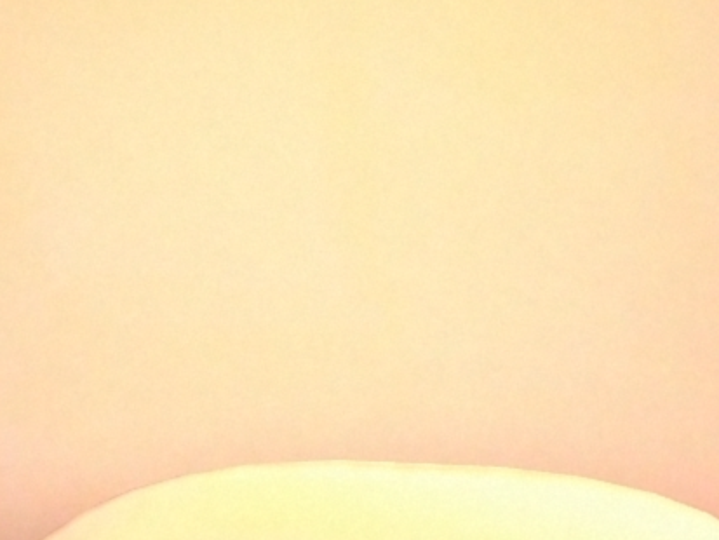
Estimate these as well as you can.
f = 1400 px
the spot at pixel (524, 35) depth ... 4.8 inches
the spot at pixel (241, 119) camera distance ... 4.9 inches
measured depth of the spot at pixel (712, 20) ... 4.7 inches
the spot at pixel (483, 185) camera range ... 4.8 inches
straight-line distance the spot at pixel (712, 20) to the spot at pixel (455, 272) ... 1.2 inches
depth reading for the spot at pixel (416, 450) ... 4.9 inches
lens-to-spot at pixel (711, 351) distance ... 4.8 inches
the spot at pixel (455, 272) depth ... 4.9 inches
